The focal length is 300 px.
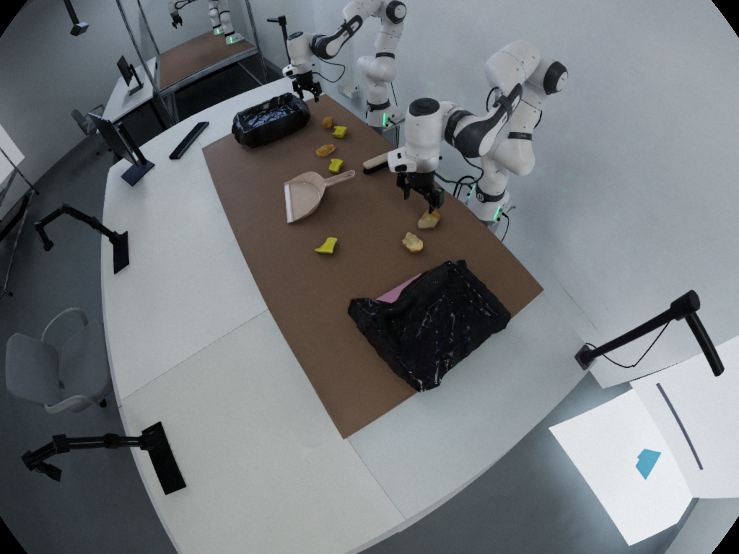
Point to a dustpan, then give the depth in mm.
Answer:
[309,195], 1160 mm

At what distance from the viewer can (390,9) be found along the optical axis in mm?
956

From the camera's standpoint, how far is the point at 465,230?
3.455ft

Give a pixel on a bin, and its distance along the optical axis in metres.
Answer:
(419,317), 0.833 metres

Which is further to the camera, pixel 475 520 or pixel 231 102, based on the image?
pixel 231 102

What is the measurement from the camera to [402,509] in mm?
637

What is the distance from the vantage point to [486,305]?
2.639 feet

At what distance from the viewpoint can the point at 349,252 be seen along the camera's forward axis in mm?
1026

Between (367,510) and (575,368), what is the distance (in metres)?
0.76

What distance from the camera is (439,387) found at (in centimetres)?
80.0

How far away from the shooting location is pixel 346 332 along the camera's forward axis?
0.89 m

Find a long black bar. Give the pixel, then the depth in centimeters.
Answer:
[195, 132], 147.4 centimeters

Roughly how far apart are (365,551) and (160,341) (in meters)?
1.37

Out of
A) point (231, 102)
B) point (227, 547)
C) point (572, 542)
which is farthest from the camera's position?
point (231, 102)

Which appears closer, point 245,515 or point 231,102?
point 245,515

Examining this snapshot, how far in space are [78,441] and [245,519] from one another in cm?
50.7

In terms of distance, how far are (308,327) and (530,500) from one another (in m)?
1.49

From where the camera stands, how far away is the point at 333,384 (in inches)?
32.08

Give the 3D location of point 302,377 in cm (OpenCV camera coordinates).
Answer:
(-19.5, 29.0, 82.8)

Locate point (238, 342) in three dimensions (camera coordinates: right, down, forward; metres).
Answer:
(-0.414, 0.207, 0.884)
